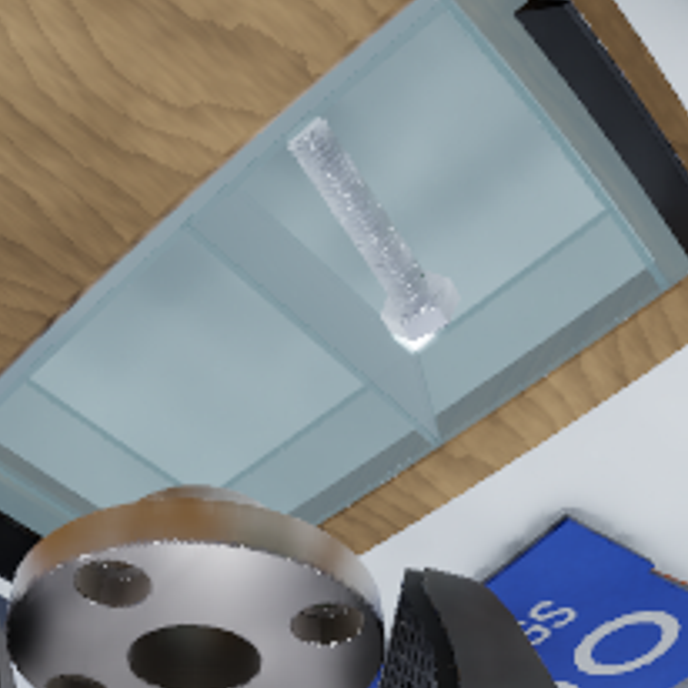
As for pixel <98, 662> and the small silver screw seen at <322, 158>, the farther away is the small silver screw seen at <322, 158>.
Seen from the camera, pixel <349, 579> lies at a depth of 11.0 centimetres.
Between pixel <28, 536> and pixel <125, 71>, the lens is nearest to pixel <125, 71>.
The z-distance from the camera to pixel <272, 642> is 11.5 centimetres.
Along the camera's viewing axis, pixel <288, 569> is 10.6 centimetres out.
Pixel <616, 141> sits 11.8 centimetres from the camera.
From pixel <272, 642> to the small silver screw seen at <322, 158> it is 7.7 centimetres.
